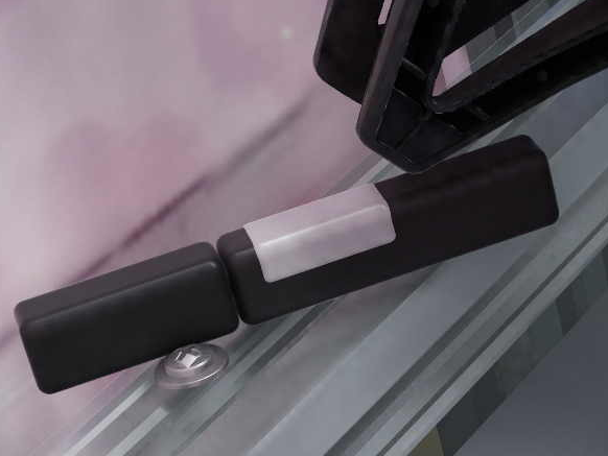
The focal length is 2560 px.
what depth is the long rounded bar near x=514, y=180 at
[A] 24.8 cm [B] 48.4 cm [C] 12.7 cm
B
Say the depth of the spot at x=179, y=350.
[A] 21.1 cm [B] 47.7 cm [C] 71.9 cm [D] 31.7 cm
B
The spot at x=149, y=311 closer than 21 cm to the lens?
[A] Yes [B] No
B
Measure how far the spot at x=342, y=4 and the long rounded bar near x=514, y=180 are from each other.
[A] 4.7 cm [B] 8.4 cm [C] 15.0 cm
A
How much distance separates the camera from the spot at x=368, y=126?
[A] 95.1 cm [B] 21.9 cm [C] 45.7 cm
C
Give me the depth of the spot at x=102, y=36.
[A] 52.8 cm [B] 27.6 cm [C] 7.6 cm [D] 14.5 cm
A
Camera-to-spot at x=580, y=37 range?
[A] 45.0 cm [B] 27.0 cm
A
